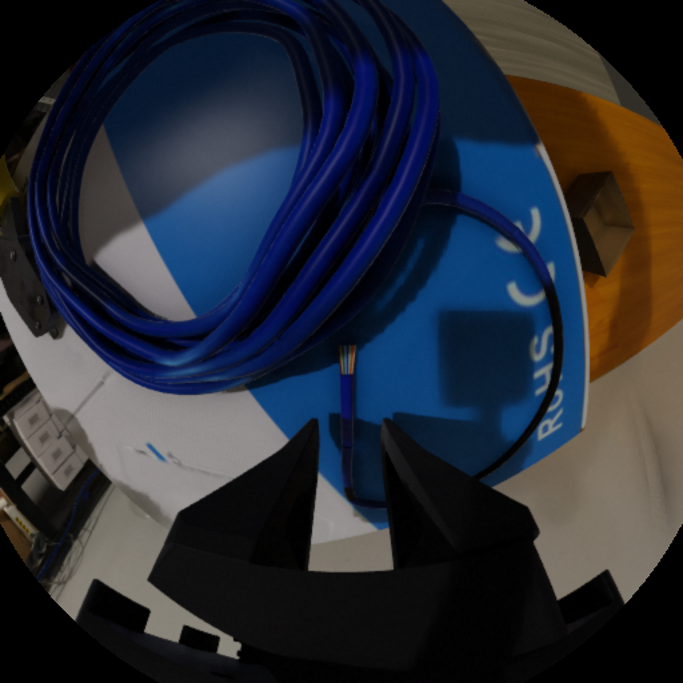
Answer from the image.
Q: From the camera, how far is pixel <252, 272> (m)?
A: The photo places pixel <252, 272> at a depth of 0.067 m.
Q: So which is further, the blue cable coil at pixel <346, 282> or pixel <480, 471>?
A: Measured from the camera, the farther of the blue cable coil at pixel <346, 282> and pixel <480, 471> is pixel <480, 471>.
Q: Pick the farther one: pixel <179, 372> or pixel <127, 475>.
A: Of pixel <179, 372> and pixel <127, 475>, the one with the larger depth is pixel <127, 475>.
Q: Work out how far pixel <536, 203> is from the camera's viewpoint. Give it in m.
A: The photo places pixel <536, 203> at a depth of 0.086 m.
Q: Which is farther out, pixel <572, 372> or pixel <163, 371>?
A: Between pixel <572, 372> and pixel <163, 371>, the object deeper in the scene is pixel <572, 372>.
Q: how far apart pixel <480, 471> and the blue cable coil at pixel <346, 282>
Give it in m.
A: The Euclidean distance from pixel <480, 471> to the blue cable coil at pixel <346, 282> measures 0.156 m.
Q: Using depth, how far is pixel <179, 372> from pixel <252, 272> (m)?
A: Taking depth into account, pixel <179, 372> and pixel <252, 272> are 0.050 m apart.
